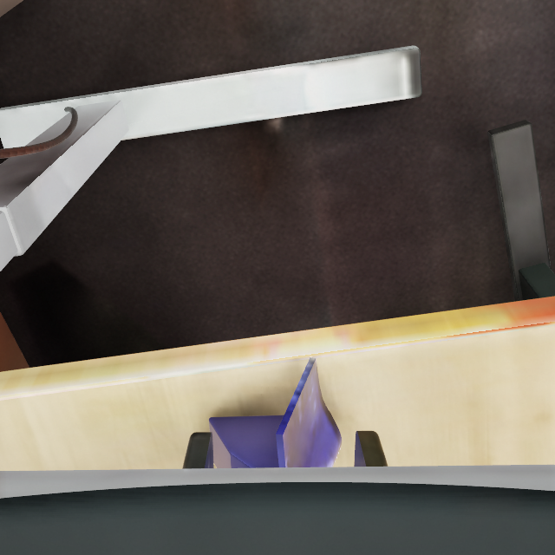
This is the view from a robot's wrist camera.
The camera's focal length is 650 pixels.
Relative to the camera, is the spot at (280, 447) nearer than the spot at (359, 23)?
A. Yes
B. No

A

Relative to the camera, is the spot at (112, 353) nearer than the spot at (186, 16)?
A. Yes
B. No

B

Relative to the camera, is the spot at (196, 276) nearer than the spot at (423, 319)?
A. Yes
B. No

B

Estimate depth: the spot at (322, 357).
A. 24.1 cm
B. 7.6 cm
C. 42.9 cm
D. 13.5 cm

A

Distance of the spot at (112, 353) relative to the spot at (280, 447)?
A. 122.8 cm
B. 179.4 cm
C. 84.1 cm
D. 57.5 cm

A

